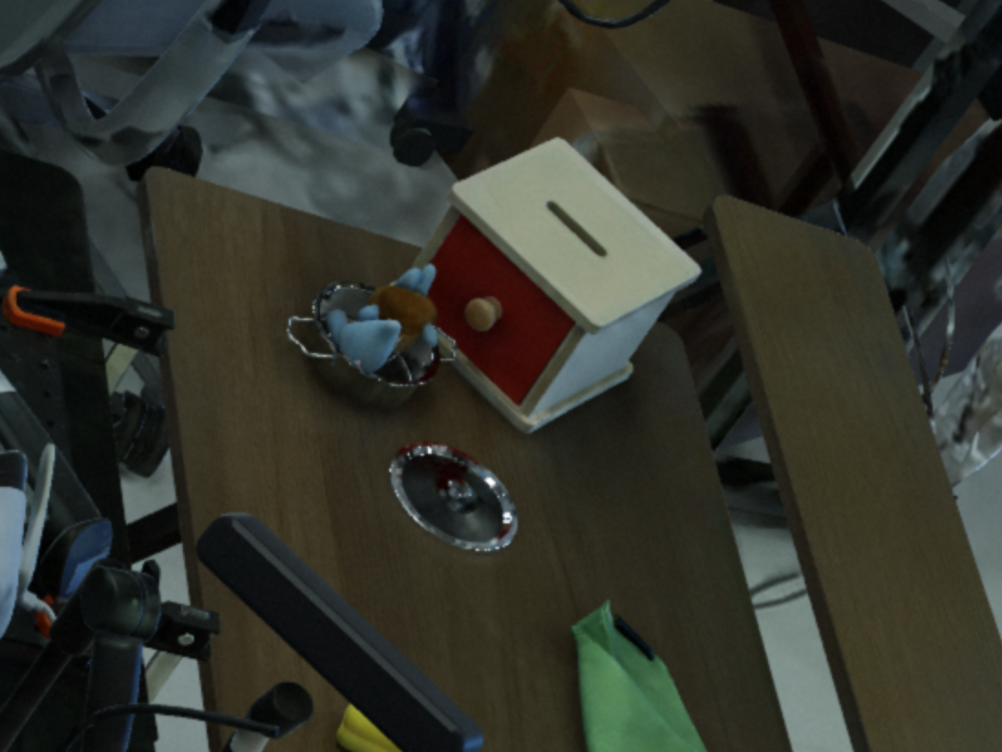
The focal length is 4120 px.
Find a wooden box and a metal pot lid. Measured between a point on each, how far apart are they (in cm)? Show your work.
Wooden box: at (507, 271), depth ~ 289.2 cm
Metal pot lid: at (461, 511), depth ~ 280.5 cm
Difference in the image plane ~ 16.2 cm
Depth difference = 289.2 - 280.5 = 8.7 cm
Total distance = sqrt(difference in the image plane**2 + depth difference**2) = sqrt(16.2**2 + 8.7**2) = 18.4 cm
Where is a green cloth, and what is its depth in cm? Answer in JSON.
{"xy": [633, 718], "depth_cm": 271.1}
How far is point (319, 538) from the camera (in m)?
2.71
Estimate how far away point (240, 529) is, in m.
2.07
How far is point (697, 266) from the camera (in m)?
2.98
